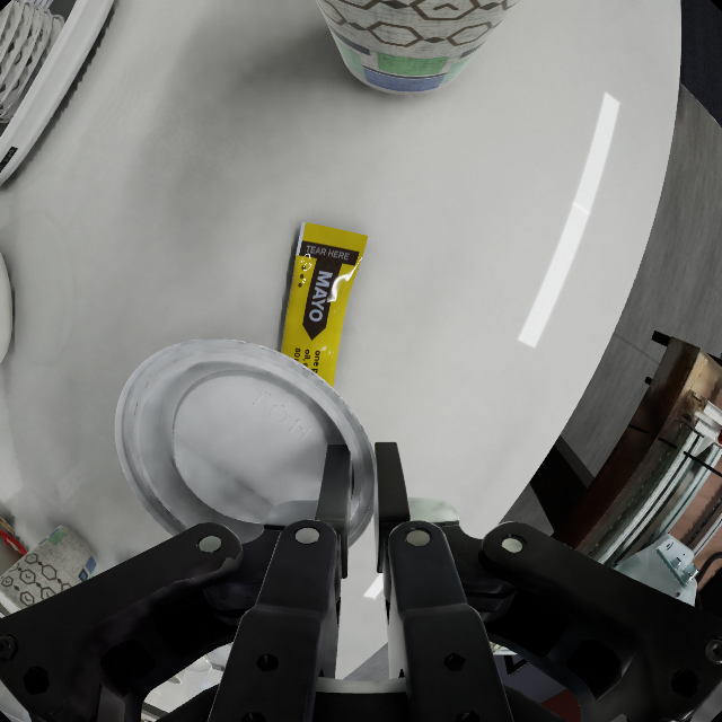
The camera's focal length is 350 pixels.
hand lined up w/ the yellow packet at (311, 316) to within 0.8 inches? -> no
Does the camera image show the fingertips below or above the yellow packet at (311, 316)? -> The fingertips appear below the yellow packet at (311, 316) in the camera image.
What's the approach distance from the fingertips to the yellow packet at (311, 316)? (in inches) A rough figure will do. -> It's 2 inches.
